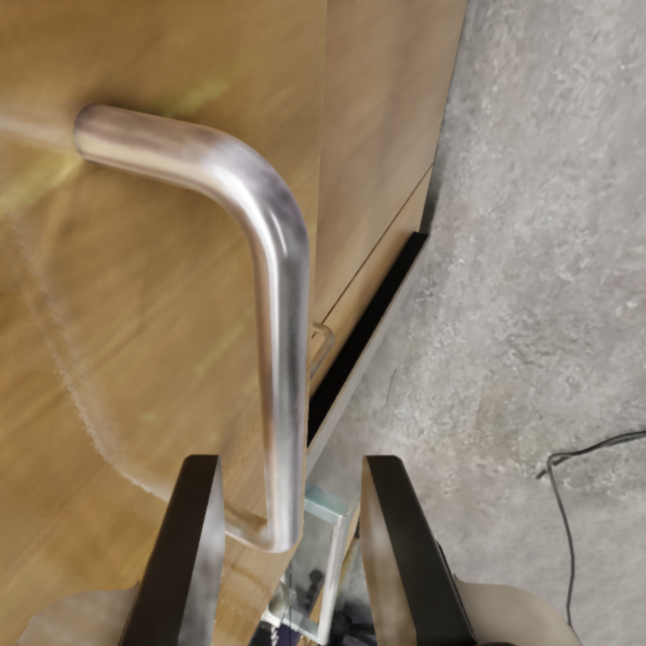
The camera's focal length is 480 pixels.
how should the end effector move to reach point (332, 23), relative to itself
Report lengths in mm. About 25 millimetres to the right, 140 millimetres up and 240 millimetres forward.
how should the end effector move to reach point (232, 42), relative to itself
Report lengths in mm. About 11 millimetres to the left, 80 millimetres up and 21 millimetres forward.
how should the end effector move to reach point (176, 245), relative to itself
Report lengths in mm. About 22 millimetres to the left, 45 millimetres up and 14 millimetres forward.
